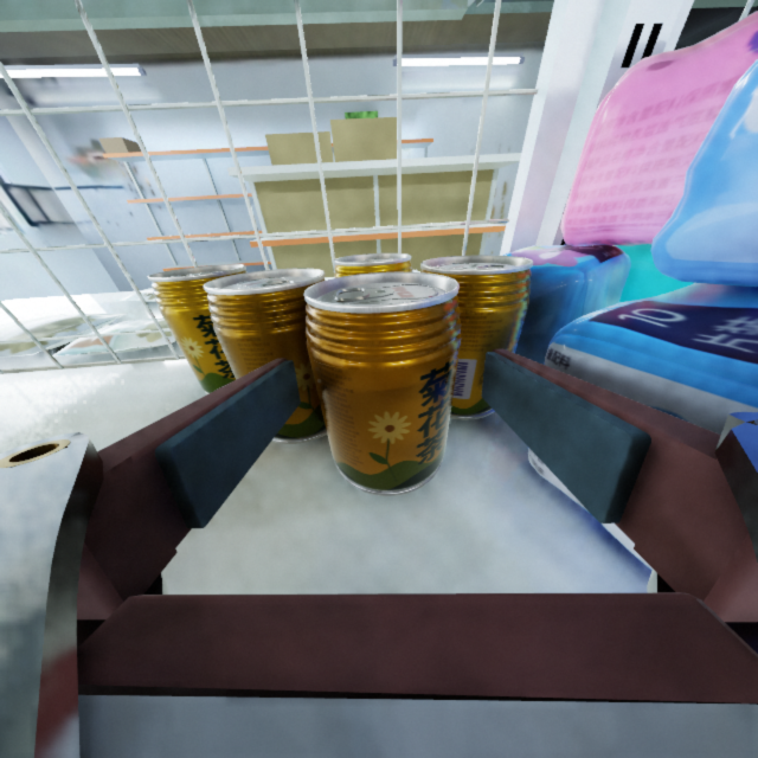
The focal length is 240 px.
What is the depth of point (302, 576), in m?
0.089
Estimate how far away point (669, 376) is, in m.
0.064
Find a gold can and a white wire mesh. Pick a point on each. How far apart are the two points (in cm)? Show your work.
Gold can: at (374, 376), depth ~ 7.6 cm
White wire mesh: at (104, 62), depth ~ 14.6 cm
Gap across the image ~ 25.6 cm
Depth gap = 14.6 - 7.6 = 7.0 cm
Total distance = sqrt(gap across the image**2 + depth gap**2) = sqrt(25.6**2 + 7.0**2) = 26.5 cm
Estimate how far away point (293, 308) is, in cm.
10.7
